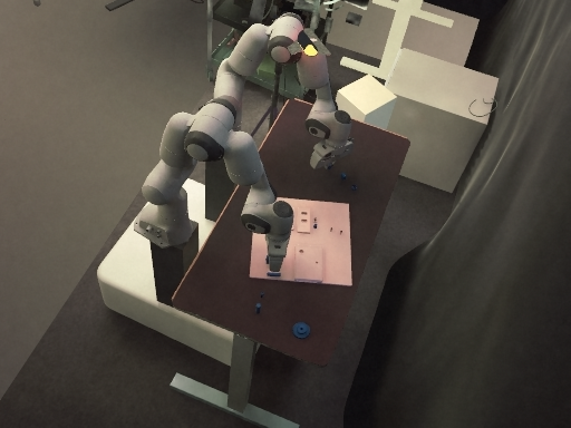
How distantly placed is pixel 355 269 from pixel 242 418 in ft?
3.162

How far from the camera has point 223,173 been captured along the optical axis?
2.758 meters

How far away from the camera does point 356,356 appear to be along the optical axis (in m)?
3.098

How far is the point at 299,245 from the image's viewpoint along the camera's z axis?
2408 millimetres

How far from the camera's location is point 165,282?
8.604 ft

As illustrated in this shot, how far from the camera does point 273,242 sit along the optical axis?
2182 mm

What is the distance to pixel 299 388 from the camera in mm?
2970

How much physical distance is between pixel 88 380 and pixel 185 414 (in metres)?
0.476

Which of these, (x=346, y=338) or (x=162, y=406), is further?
(x=346, y=338)

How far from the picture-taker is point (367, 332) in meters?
3.180

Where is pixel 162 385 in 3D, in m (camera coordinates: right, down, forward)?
(-0.571, 0.793, 2.910)

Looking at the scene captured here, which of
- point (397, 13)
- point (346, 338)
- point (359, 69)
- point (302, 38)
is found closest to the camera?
point (302, 38)

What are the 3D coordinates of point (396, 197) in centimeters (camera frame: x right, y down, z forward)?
(65.8, -9.6, 372.4)

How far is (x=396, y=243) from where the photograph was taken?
3.528 metres

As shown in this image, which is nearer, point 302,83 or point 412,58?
point 302,83

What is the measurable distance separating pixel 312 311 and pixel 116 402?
1.149m

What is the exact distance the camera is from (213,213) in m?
3.023

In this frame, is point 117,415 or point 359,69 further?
point 359,69

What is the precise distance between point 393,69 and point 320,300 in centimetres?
168.3

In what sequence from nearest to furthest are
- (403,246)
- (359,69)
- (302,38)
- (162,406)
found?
1. (302,38)
2. (162,406)
3. (403,246)
4. (359,69)

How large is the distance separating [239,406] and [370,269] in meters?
1.071

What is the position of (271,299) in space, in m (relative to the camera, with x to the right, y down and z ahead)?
(-0.051, 0.310, 2.281)

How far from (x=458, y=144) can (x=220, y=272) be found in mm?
1741
